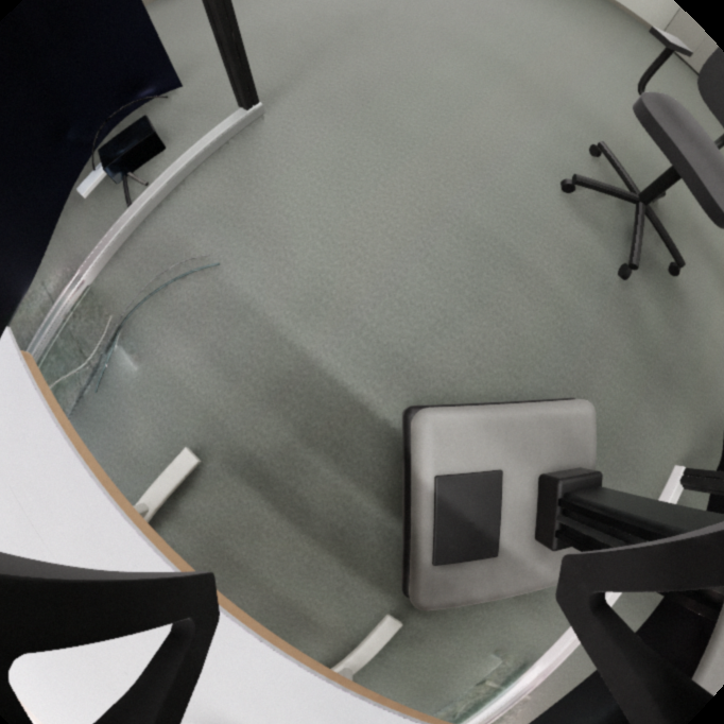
* **depth to point (231, 246):** 35.5 inches
* **point (418, 496) depth from viewpoint:** 25.5 inches
* **proximity winner point (164, 564) vs point (275, 485):** Point (164, 564)
* **point (101, 653) depth value:** 5.8 inches
